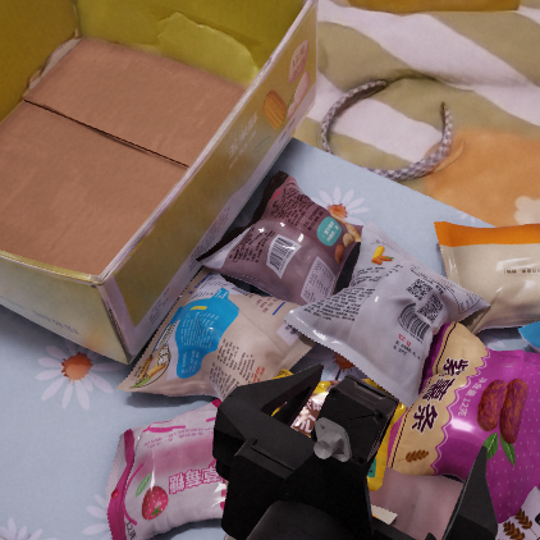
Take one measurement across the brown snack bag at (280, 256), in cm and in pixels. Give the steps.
True size ≈ 7.9 cm
Opposite edges: (259, 287), (317, 204)
Apparent size = √((317 - 259)² + (287 - 204)²) = 101 px
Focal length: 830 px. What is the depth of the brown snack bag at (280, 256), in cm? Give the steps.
Distance = focal length · true size / apparent size = 830 · 7.9 / 101 = 64.9 cm
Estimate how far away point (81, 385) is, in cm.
62.7
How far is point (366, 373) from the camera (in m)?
0.59
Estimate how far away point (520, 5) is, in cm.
105.0
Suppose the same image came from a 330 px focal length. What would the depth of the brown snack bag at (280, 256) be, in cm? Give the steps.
Distance = focal length · true size / apparent size = 330 · 7.9 / 101 = 25.8 cm
